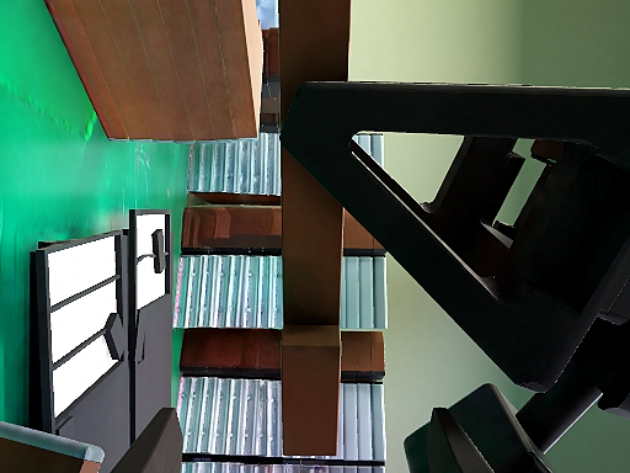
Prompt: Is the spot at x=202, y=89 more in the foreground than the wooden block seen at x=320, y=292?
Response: no

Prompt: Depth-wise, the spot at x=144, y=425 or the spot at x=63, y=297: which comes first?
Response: The spot at x=63, y=297 sits closer.

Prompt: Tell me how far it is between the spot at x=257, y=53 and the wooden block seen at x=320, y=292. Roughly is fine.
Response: roughly 27cm

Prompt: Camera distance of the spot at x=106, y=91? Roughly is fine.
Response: I'd say 34cm.

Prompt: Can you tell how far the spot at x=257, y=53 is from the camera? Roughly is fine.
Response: About 36cm from the camera.

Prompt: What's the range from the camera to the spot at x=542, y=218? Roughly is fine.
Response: It's roughly 11cm from the lens.

